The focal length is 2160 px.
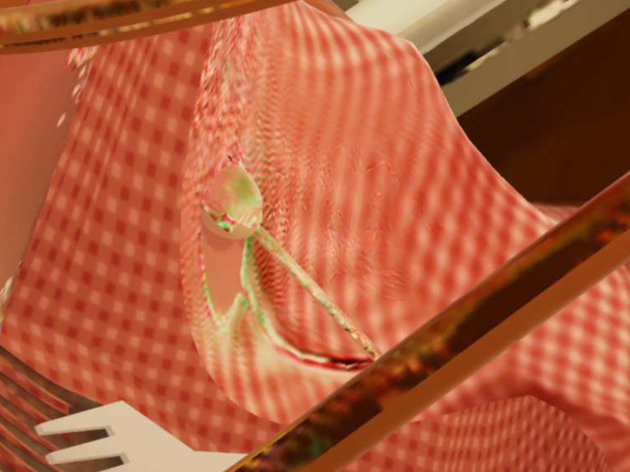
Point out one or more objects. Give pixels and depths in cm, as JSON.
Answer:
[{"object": "wicker basket", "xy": [549, 275], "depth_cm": 27.1}]

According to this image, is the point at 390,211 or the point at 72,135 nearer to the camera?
the point at 72,135

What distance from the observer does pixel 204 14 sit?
0.332 metres

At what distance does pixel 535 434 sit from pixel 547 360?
1.9cm

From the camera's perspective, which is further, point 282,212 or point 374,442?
point 282,212

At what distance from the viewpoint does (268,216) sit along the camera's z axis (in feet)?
1.715

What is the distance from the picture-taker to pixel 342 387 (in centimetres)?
28.6

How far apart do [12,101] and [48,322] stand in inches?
4.25

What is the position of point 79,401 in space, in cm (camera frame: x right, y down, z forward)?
(-5.2, 3.7, 47.7)

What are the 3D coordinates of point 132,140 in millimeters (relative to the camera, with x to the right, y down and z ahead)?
(-40, -21, 469)

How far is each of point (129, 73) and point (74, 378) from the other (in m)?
0.074

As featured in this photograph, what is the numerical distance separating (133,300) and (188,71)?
0.197ft

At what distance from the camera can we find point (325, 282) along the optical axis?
54.4cm

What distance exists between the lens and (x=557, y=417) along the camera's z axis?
0.540 metres

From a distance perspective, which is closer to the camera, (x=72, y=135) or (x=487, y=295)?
(x=487, y=295)

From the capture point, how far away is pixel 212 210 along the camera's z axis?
19.43 inches

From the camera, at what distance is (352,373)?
541mm

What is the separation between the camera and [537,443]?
54.5 cm
